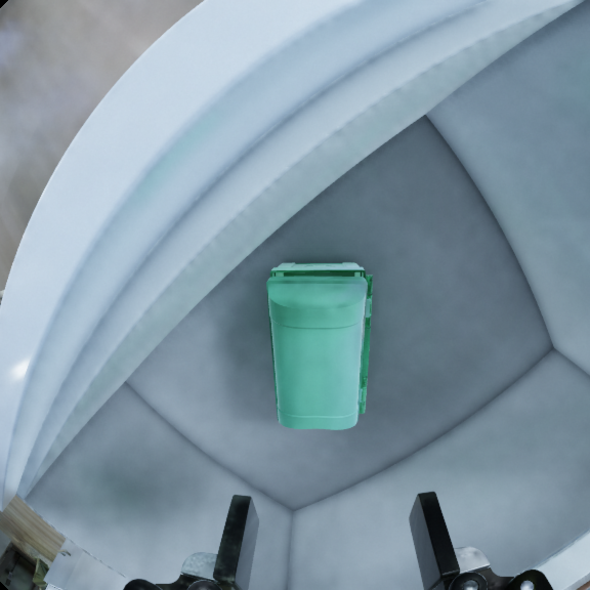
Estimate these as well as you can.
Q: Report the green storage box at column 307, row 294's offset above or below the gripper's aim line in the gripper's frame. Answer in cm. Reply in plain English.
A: The gripper's vertical error to the green storage box at column 307, row 294, expressed in its own frame, is 4.6 centimeters up.
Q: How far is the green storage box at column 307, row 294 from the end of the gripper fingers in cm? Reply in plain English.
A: The green storage box is located 13.6 centimeters from the end effector's fingertips.
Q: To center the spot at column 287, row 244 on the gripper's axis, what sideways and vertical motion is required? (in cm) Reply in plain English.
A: To center the spot at column 287, row 244 on the tool axis, the gripper moves 4.0 centimeters to the left and 6.9 centimeters up.
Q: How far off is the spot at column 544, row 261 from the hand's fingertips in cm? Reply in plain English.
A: The gap between the jaw tips and the spot at column 544, row 261 is about 26.4 centimeters.
